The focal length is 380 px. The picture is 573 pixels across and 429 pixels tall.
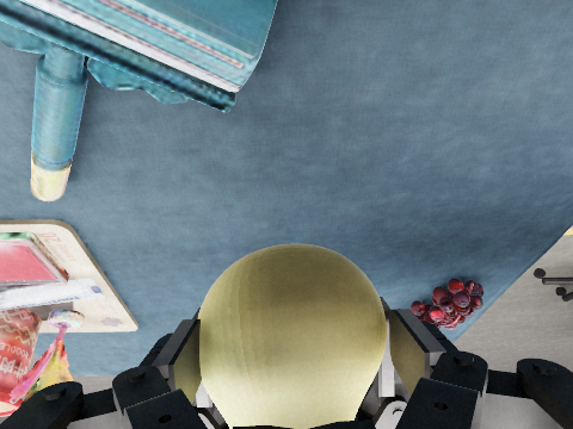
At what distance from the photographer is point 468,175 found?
1.065 feet

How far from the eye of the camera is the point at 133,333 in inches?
22.66

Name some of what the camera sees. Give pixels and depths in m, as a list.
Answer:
- colourful ornament (57, 360): 0.465 m
- beige board (112, 311): 0.498 m
- yellow pear (297, 368): 0.122 m

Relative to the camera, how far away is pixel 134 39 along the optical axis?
171mm

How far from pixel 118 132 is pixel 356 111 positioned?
0.562 feet

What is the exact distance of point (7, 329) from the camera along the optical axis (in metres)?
0.453

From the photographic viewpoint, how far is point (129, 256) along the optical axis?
1.335 feet

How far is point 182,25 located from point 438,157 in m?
0.224

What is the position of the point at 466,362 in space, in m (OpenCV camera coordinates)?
(0.047, 0.039, 0.099)

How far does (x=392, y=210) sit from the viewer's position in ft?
1.179

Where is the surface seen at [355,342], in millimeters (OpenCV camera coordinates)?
(23, 44, 129)

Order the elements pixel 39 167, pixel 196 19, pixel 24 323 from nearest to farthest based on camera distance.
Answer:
1. pixel 196 19
2. pixel 39 167
3. pixel 24 323

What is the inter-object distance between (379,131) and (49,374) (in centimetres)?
46.6

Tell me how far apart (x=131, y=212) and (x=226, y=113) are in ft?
0.480

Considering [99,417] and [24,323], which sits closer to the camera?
[99,417]

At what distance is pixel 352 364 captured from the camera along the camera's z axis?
128 mm

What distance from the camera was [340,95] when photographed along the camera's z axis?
25.7cm

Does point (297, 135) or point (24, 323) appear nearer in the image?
point (297, 135)
